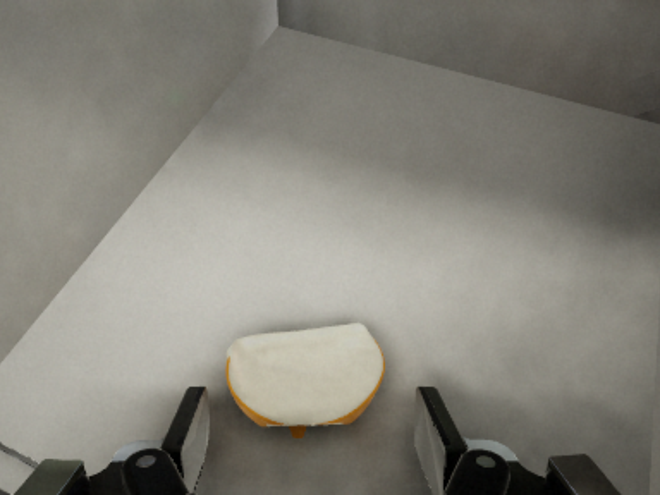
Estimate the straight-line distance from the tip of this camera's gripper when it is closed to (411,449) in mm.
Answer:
41

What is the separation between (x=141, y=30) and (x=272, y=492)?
7.40 inches

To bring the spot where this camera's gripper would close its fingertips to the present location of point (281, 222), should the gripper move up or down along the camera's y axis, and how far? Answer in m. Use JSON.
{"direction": "up", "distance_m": 0.066}

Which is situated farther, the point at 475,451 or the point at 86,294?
the point at 86,294

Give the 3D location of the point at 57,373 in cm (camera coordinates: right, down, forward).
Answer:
(-10.6, 4.9, 20.0)

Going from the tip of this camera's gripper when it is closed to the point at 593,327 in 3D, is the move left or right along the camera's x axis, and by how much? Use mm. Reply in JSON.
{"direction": "right", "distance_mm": 115}

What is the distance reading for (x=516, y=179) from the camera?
27.0cm

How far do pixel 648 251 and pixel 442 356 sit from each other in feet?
0.372

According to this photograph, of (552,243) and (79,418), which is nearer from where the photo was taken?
(79,418)

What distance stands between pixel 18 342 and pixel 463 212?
20.3 cm

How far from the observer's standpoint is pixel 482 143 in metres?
0.284

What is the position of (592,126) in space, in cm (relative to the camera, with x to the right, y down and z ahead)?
(14.2, -6.6, 29.6)

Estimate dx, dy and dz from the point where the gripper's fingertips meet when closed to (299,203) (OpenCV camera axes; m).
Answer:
(-0.008, -0.075, 0.071)

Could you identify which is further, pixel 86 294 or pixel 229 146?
pixel 229 146

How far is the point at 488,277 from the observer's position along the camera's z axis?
0.235 metres

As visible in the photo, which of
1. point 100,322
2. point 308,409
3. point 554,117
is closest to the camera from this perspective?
point 308,409

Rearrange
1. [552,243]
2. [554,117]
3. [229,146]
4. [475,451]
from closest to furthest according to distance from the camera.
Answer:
[475,451], [552,243], [229,146], [554,117]

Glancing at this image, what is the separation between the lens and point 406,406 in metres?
0.200

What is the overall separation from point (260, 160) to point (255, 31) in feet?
0.311

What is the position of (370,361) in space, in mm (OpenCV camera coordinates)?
(14, 41, 190)

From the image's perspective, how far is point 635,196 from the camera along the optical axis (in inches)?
10.50

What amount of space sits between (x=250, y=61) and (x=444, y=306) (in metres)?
0.193

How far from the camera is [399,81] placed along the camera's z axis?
1.024 feet

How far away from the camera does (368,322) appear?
22.0 centimetres

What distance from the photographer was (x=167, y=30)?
23.3 cm

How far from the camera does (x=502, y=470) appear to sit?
0.422ft

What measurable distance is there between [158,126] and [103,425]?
0.453 ft
